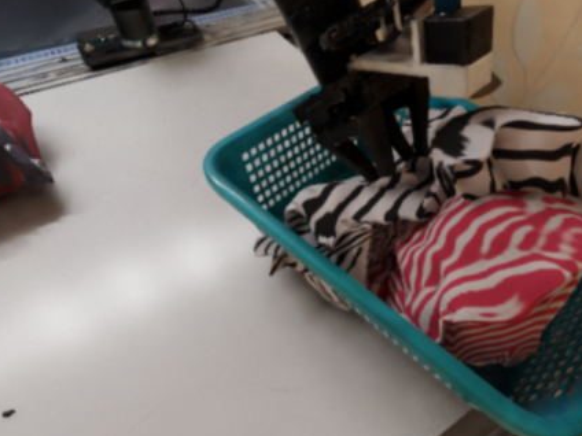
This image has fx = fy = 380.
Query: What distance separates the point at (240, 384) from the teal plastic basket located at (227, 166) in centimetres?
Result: about 20 cm
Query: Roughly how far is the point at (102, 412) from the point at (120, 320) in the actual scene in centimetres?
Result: about 8 cm
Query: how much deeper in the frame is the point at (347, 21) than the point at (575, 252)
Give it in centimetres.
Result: about 5 cm
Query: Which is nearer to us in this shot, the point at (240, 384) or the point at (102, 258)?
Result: the point at (240, 384)
